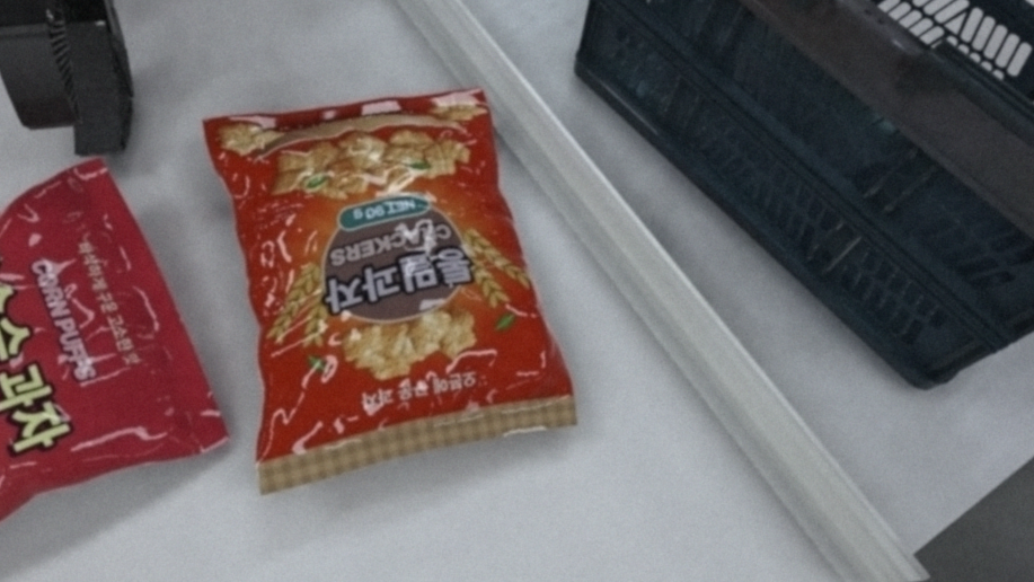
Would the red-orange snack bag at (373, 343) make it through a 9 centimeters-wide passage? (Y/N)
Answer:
N.
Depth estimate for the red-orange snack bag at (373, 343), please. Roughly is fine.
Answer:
35 centimeters.
